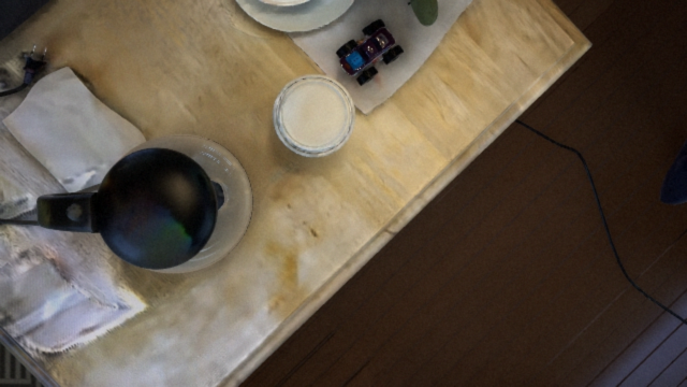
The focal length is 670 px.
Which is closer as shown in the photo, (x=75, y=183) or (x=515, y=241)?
(x=75, y=183)

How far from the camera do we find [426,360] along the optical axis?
176.9 cm

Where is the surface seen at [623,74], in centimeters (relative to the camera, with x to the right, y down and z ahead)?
(73.4, -31.1, 176.6)

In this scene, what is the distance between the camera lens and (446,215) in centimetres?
176.1

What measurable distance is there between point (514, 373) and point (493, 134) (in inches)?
43.59

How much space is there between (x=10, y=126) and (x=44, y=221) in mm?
211

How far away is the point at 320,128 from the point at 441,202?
1.079 meters

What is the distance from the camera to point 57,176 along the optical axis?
80.8cm

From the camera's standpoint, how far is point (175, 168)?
0.624 metres

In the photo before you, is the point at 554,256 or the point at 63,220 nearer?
the point at 63,220

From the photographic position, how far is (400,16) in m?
0.837

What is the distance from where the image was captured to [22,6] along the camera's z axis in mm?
768

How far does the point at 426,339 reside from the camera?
1768mm

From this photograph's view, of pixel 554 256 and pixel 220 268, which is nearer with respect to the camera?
pixel 220 268

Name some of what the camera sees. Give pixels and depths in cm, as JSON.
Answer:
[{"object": "off-white rectangular slab", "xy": [83, 151], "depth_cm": 81.2}, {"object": "glass electric kettle", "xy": [180, 177], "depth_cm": 62.3}, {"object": "toy monster truck", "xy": [366, 47], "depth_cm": 78.8}]

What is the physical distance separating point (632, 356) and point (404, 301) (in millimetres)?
628

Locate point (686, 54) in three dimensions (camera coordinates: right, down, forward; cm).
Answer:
(90.3, -36.6, 177.0)

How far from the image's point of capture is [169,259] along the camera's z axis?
63.0 centimetres
